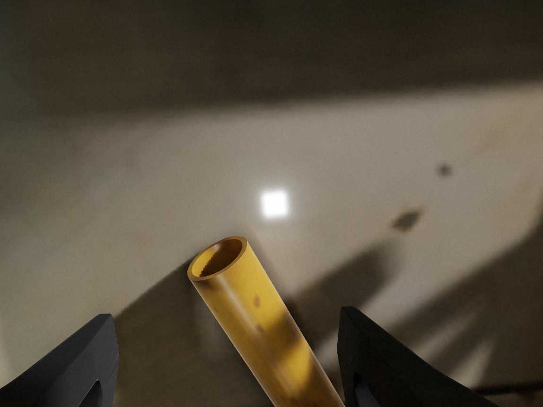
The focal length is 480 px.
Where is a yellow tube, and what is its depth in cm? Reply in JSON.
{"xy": [229, 298], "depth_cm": 12.9}
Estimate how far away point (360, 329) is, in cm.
9.4
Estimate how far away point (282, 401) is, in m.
0.145
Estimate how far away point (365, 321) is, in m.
0.098
